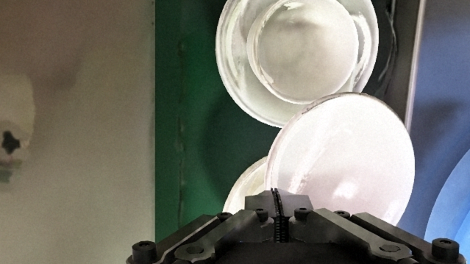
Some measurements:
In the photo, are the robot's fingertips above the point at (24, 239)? yes
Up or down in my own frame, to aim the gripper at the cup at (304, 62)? up
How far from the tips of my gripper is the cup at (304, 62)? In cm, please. 14.2 centimetres
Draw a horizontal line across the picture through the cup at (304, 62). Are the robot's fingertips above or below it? below
